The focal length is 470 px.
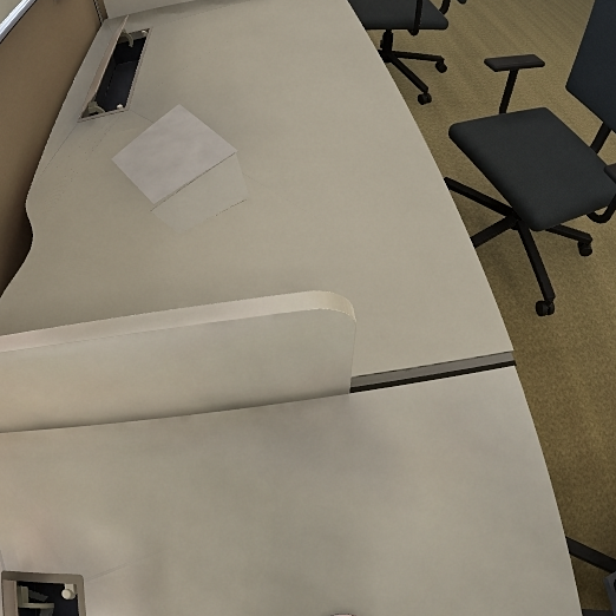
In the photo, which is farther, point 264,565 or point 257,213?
point 257,213

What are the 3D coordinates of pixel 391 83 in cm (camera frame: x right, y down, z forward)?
(18.6, -51.3, 97.3)

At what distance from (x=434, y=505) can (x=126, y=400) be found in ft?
1.282

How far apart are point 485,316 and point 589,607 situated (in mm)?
1154

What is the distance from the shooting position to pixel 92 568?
18.87 inches

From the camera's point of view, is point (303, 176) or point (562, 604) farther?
point (303, 176)

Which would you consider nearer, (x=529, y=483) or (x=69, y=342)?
(x=69, y=342)

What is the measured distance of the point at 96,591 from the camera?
463mm

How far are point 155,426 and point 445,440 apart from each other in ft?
1.230

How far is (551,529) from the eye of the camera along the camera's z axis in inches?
19.07

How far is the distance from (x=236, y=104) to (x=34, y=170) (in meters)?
0.473

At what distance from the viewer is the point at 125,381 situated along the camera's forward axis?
0.481 metres

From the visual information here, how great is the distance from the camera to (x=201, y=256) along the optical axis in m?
0.722

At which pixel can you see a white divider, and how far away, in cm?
(118, 385), 48.6 cm

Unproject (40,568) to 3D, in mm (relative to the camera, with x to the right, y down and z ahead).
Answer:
(-351, 333, 475)

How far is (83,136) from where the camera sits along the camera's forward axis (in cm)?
92.5

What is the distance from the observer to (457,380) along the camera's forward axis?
59.8cm

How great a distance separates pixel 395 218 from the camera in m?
0.749
